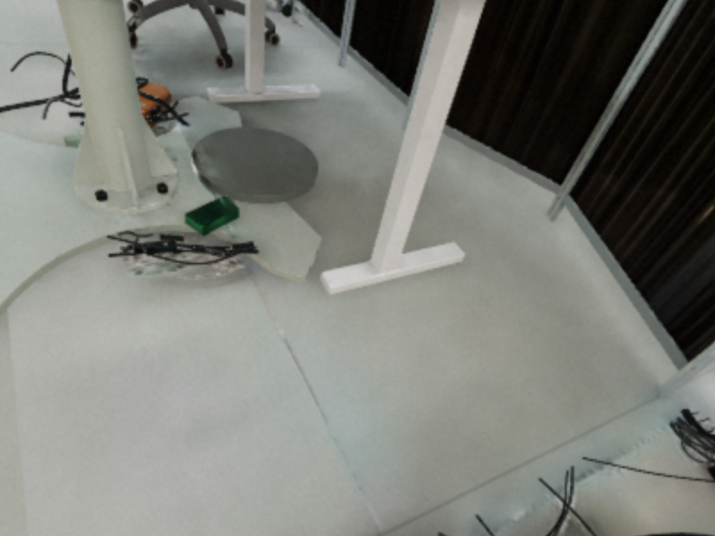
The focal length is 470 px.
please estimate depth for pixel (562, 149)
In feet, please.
4.7ft
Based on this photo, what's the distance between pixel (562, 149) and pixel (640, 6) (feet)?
1.2ft
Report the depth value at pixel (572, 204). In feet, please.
4.7ft
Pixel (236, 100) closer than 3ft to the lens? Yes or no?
No
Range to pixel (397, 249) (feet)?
3.6ft
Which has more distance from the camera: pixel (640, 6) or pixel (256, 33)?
Pixel (256, 33)
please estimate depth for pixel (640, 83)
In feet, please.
4.0ft
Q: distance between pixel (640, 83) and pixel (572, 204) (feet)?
1.1ft
